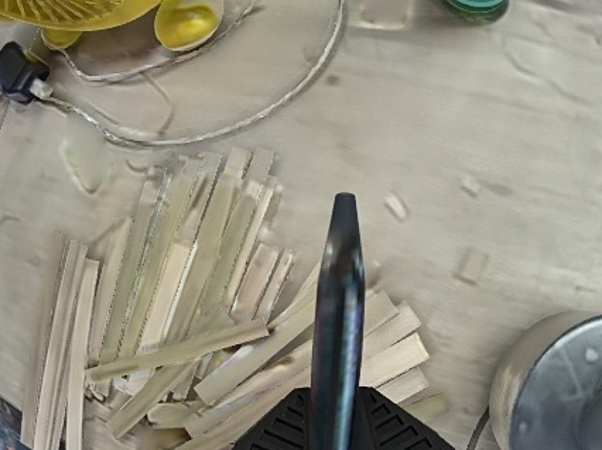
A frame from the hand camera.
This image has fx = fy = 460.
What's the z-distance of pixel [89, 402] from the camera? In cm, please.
28.3

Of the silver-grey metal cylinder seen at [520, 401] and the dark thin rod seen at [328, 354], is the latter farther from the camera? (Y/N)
N

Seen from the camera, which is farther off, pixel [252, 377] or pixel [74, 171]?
pixel [74, 171]

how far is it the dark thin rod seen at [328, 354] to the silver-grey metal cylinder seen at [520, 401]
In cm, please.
13.1

